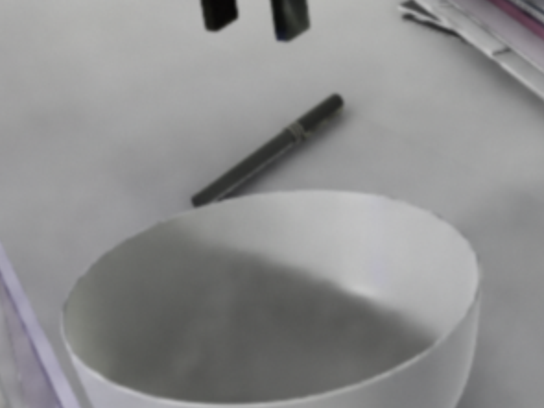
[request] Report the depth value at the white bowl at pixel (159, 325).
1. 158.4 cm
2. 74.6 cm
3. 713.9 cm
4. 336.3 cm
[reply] 2
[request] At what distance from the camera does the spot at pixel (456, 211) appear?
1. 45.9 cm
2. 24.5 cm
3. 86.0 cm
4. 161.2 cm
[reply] 3
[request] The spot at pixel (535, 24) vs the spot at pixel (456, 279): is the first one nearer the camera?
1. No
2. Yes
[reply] 1
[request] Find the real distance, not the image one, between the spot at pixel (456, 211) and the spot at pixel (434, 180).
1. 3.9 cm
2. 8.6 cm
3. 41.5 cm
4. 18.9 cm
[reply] 1
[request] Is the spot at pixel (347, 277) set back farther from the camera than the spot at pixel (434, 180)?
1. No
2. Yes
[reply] 1
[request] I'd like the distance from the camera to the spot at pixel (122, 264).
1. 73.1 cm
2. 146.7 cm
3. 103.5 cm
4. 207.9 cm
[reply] 1
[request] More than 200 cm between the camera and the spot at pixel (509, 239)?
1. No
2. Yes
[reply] 1
